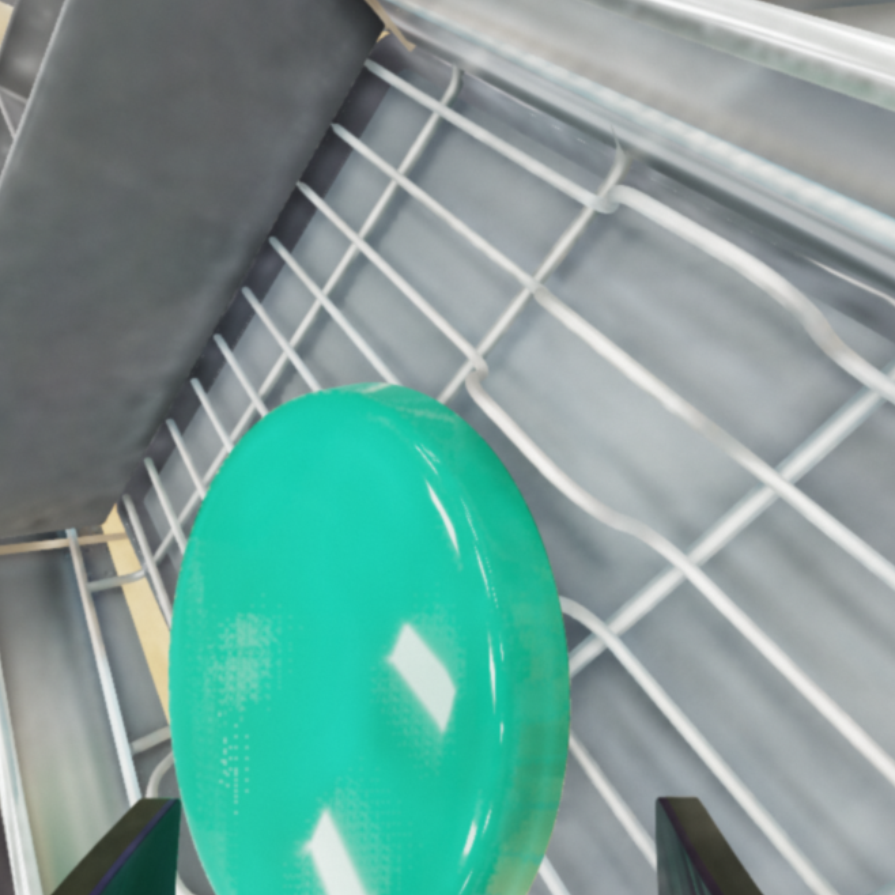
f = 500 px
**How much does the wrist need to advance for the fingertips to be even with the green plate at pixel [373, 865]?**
About 0.03 m

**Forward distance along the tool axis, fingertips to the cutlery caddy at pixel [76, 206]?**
About 0.06 m

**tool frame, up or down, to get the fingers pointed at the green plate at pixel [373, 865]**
Down

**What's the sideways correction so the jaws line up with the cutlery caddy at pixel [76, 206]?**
Left: 0.12 m

